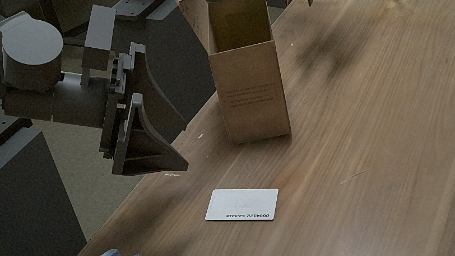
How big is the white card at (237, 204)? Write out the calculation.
Physical size ≈ 8.6 cm
Edges: (209, 204), (276, 204)
Apparent size = 276 - 209 = 67 px
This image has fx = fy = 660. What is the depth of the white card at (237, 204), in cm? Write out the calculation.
Depth = focal length · physical size / apparent size = 660 · 8.6 / 67 = 84.7 cm
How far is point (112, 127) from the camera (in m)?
0.718
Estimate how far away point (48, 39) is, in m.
0.656
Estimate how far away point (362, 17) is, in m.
1.196
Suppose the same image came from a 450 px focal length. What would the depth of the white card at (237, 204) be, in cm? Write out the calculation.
Depth = focal length · physical size / apparent size = 450 · 8.6 / 67 = 57.8 cm
